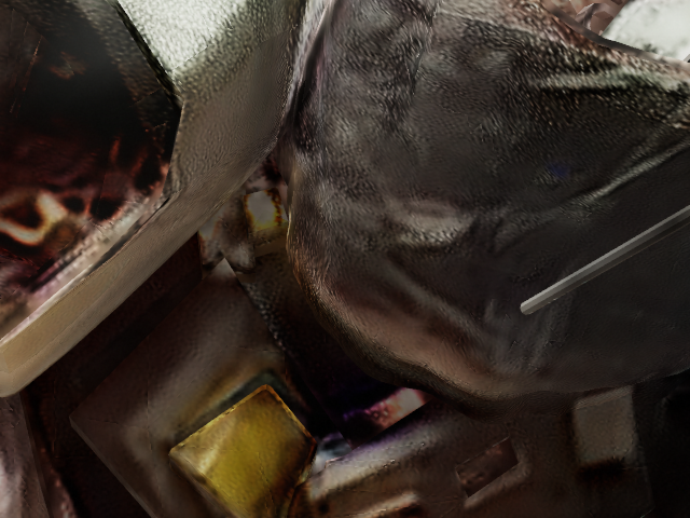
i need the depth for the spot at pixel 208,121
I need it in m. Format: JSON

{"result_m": 0.655}

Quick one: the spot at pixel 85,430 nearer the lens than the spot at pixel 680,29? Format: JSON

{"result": false}

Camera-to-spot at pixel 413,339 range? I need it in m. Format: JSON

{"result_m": 0.704}

